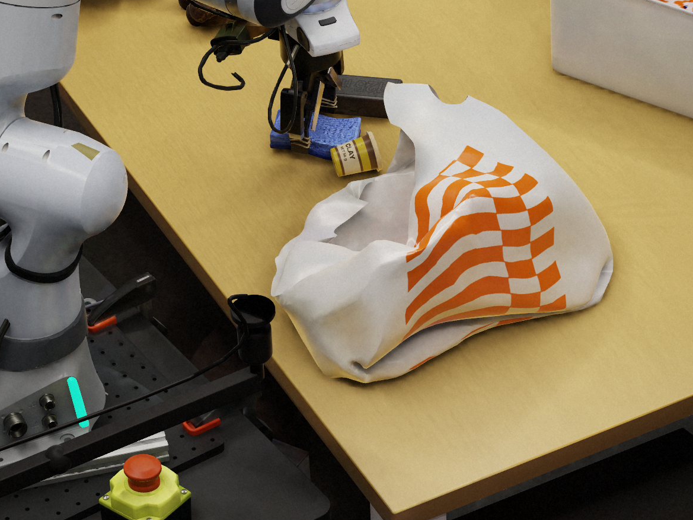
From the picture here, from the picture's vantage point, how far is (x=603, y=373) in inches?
114.99

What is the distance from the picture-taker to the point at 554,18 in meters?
3.327

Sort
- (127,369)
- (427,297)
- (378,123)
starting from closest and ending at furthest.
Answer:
(427,297) → (127,369) → (378,123)

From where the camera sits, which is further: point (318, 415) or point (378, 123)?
point (378, 123)

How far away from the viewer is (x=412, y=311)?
284.8 cm

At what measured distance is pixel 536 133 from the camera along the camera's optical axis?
3278 mm

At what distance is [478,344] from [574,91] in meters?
0.515

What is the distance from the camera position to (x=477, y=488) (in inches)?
110.29

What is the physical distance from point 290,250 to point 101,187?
36.4 centimetres

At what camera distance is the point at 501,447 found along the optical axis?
2.832m

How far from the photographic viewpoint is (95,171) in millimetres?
2668

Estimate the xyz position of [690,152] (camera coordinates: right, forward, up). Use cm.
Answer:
(43.1, 323.8, 13.5)

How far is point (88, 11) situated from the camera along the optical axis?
11.561 feet

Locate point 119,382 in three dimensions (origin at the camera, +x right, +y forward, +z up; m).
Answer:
(-0.267, 3.041, -0.144)

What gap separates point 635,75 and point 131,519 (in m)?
0.928

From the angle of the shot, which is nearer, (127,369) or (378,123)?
(127,369)

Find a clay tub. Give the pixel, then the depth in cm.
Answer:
(351, 162), 319.5 cm

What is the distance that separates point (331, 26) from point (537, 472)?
61.7 centimetres
